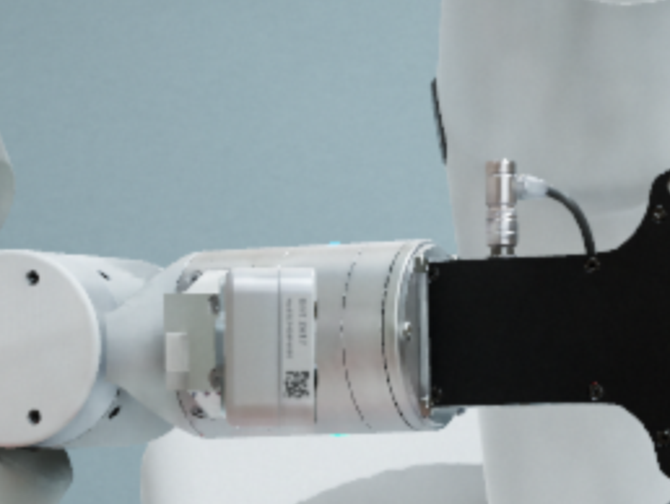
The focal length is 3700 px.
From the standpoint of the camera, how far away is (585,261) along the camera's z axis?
41.99 inches

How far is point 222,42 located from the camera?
9.637 ft

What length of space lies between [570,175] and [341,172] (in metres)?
0.993

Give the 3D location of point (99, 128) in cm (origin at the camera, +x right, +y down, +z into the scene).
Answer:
(-18.0, -9.5, 284.6)

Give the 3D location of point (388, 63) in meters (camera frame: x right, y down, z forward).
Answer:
(0.041, -0.147, 2.887)

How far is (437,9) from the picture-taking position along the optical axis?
2.950 metres

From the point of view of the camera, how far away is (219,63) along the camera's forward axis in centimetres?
291.1

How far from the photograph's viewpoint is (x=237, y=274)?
96.5 cm

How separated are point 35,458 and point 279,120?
5.564ft

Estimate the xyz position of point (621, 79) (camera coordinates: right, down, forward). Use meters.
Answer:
(0.130, -0.078, 1.670)

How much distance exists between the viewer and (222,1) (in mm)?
2993

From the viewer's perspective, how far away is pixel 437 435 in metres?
2.014

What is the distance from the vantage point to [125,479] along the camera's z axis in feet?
8.105

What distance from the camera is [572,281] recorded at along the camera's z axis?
1.068 m
